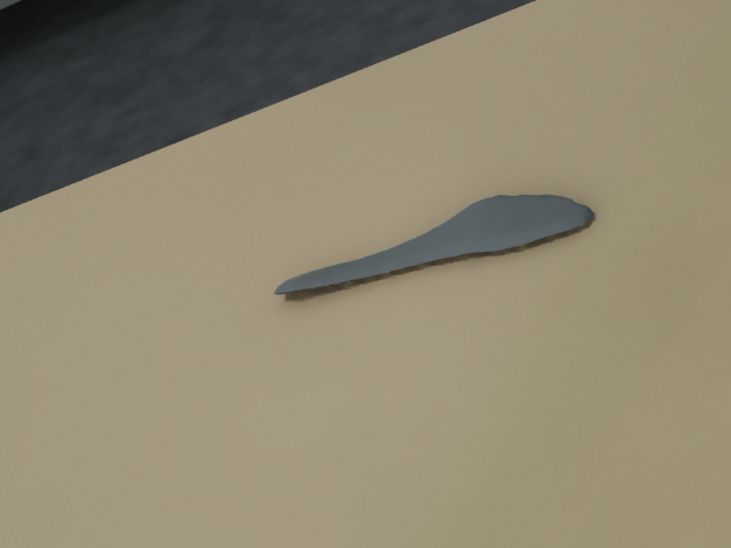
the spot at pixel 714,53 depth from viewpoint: 62.3 centimetres
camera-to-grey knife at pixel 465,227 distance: 59.8 centimetres
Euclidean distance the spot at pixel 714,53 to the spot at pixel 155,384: 16.2 centimetres
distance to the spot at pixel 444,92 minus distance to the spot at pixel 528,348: 11.3 centimetres
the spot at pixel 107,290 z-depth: 66.1 centimetres
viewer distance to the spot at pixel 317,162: 66.8 centimetres
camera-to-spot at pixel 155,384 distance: 61.2 centimetres
